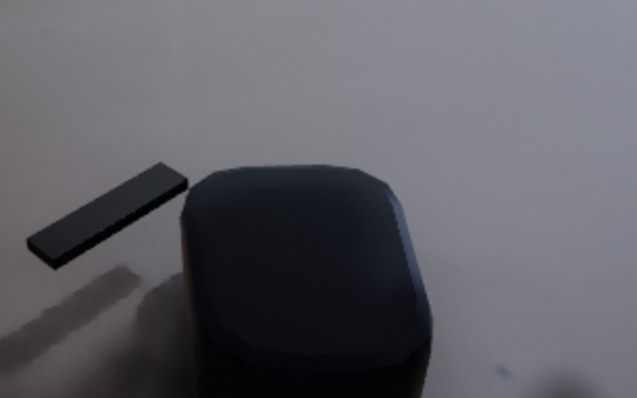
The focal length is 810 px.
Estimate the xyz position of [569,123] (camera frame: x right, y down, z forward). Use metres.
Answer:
(0.097, -0.029, 0.323)

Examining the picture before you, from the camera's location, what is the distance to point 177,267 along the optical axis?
246mm

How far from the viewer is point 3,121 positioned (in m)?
0.30

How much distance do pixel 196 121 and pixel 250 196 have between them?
0.10 m

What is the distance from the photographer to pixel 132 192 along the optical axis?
222 millimetres

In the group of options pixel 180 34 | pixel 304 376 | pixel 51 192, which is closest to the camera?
pixel 304 376

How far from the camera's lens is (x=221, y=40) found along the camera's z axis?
1.191ft

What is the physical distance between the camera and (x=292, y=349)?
0.18 meters

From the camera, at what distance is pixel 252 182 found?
8.84 inches

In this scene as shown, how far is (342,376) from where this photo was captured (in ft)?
0.58

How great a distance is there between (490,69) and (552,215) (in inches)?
3.86

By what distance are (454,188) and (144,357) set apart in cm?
12.6

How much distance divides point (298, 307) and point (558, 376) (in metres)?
0.08

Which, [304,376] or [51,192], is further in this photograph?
[51,192]

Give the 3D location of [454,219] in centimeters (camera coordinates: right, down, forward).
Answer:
(4.5, 0.7, 27.3)

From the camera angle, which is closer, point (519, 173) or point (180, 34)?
point (519, 173)

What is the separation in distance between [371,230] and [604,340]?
0.253 feet

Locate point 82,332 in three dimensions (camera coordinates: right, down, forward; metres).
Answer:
(-0.067, 0.038, 0.223)

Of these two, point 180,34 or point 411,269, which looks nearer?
point 411,269

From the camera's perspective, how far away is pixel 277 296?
19.0cm

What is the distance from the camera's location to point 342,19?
0.39 meters

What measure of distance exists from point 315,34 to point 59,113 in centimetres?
12.5

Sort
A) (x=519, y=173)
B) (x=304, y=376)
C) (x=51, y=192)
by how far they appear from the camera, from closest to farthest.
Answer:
(x=304, y=376), (x=51, y=192), (x=519, y=173)
